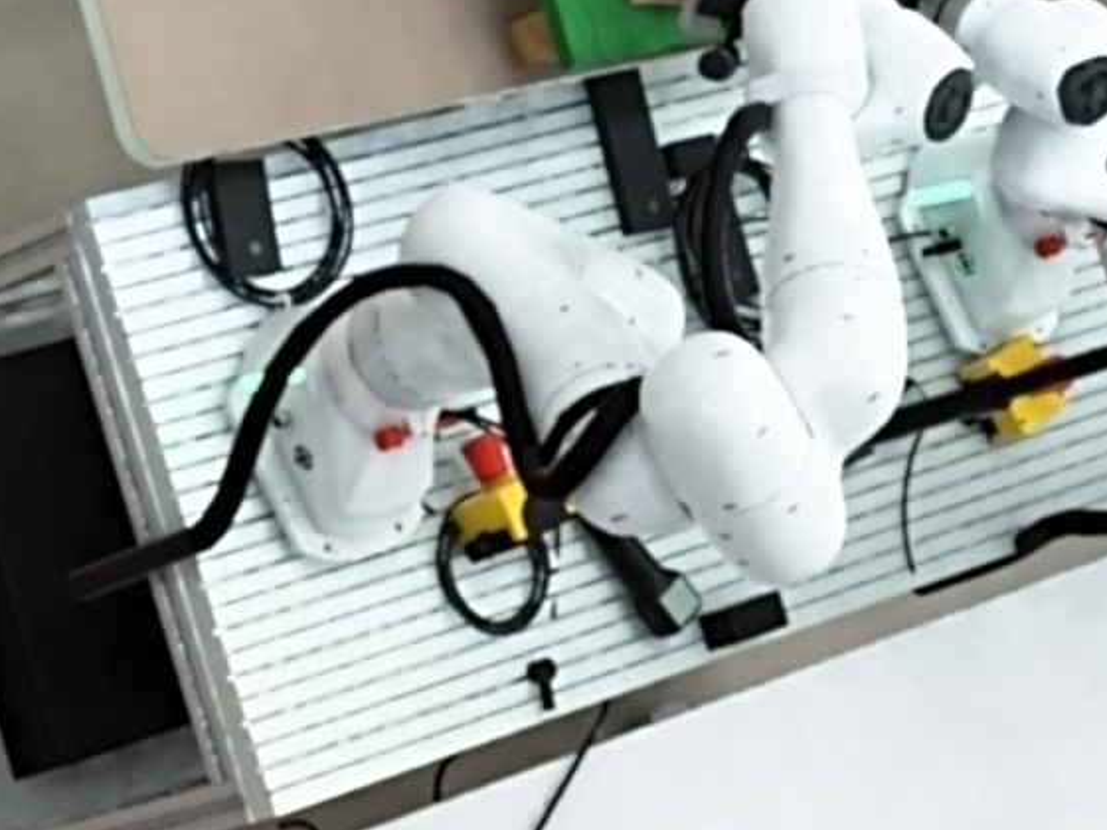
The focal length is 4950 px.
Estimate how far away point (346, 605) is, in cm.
424.0
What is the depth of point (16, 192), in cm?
508.8
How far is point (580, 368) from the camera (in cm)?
385.0
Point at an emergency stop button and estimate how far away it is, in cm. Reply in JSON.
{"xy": [501, 524], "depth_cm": 428.7}
